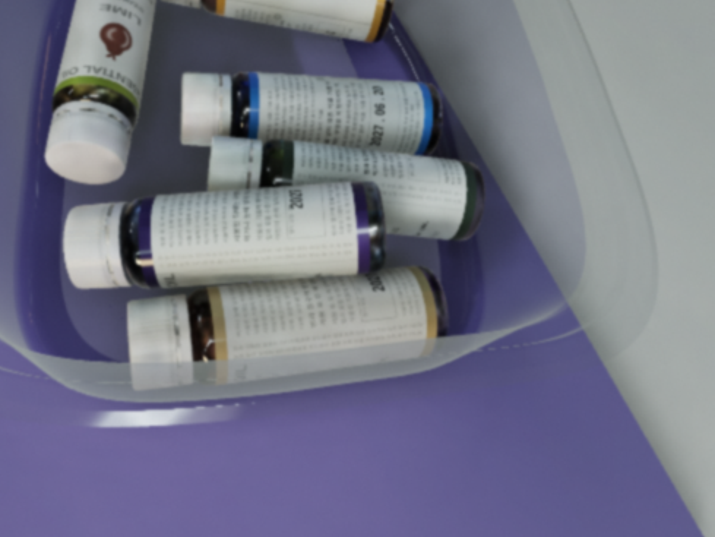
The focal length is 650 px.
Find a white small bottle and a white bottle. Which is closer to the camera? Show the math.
White small bottle: pixel (205, 243), depth: about 15.6 cm
White bottle: pixel (126, 24), depth: about 19.2 cm
Comparison: 15.6 < 19.2
Answer: white small bottle
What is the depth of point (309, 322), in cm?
15.5
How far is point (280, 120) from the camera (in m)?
0.187
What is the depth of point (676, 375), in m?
0.198
